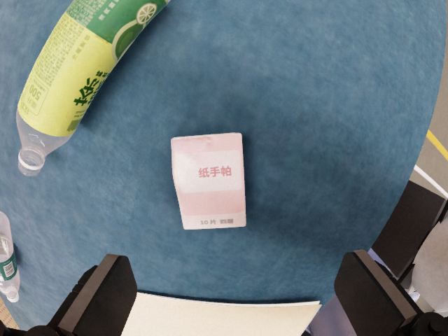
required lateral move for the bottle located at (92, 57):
left
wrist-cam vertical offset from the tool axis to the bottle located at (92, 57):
4 in up
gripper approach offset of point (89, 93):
3 in
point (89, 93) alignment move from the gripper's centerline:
4 in to the left, then 3 in up
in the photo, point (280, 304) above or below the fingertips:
below
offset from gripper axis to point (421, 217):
12 in to the right, then 3 in down
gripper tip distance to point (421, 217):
13 in
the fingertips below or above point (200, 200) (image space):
below
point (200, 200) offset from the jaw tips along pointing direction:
4 in
